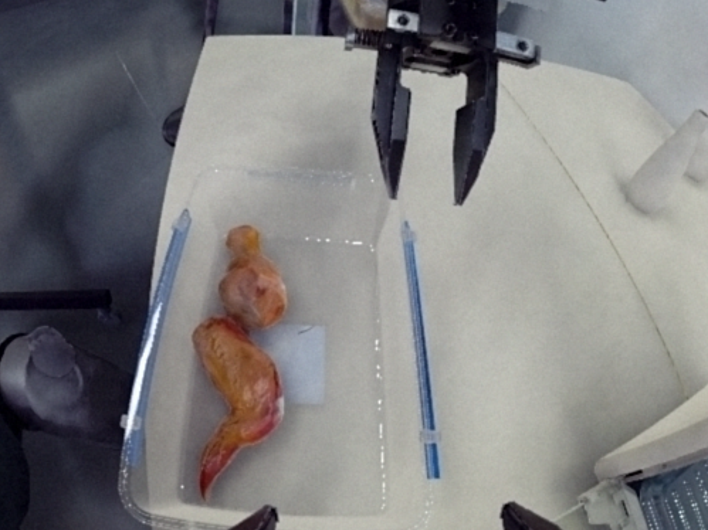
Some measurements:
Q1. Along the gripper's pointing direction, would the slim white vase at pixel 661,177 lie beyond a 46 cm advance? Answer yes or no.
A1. no

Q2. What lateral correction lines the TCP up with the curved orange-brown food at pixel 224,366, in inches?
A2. 3.2 in to the left

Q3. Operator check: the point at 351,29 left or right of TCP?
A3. left

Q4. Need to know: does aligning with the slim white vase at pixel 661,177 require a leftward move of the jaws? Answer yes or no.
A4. no

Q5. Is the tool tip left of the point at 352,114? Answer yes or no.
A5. no

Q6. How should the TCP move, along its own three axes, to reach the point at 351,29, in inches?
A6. 0.6 in to the left, then 6.3 in up, then 4.9 in forward

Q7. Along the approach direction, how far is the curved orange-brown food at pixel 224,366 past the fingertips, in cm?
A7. 10.8 cm

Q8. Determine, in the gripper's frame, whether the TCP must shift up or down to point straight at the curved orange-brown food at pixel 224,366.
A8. down

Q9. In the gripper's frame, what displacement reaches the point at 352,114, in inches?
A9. 1.1 in to the left, then 5.9 in up, then 13.1 in forward

